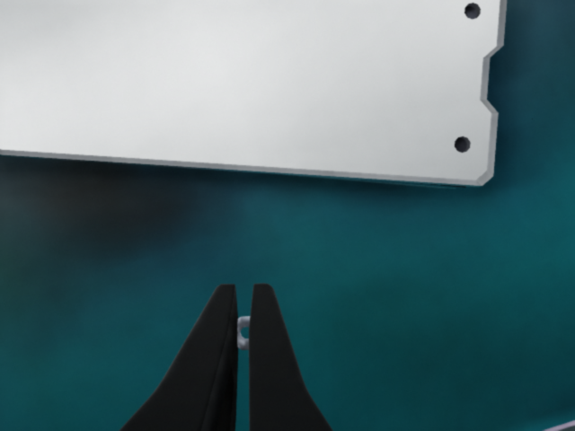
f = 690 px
Measured from the camera, the closer of the spot at (493, 30) and the spot at (184, 358) is the spot at (184, 358).
The spot at (479, 43) lies at roughly 166 millimetres from the camera.
The spot at (246, 6) is at a depth of 165 millimetres.
From where the picture was taken, the spot at (374, 131) is about 167 millimetres away.
From the lens, the spot at (384, 142) is about 167 millimetres away.
The z-distance from the camera to the spot at (464, 81) is 166 millimetres.
